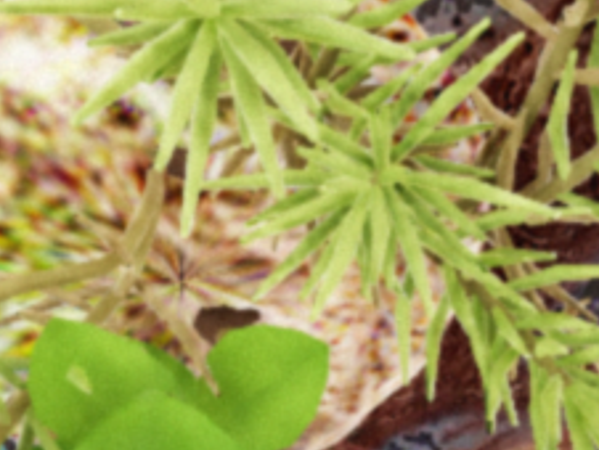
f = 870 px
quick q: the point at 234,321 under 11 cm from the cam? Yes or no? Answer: no
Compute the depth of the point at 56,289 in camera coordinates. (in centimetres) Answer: Maybe 13.1 cm.
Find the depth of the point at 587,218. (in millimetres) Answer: About 155 mm from the camera.
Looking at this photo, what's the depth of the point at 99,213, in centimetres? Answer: About 17.9 cm from the camera.
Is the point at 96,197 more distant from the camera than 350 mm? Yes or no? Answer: no
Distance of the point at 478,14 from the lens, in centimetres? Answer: I'd estimate 27.0 cm.
